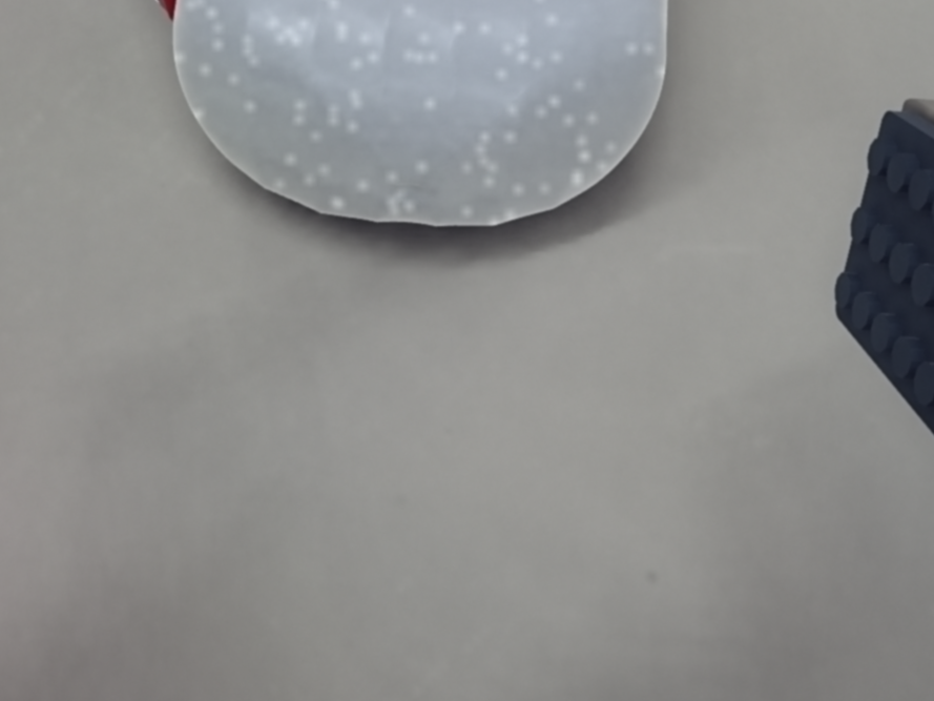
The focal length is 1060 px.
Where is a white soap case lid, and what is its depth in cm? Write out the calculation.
Pixel: (384, 23)
Edges: (173, 36), (664, 71)
Span in pixels = √((664 − 173)² + (71 − 36)²) = 492 px
Real span ≈ 6.2 cm
Distance from the camera = focal length × real span / span in pixels = 1060 × 6.2 / 492 = 13.4 cm
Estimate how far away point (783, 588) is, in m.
0.14
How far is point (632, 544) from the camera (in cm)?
14.2
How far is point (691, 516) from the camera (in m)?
0.14
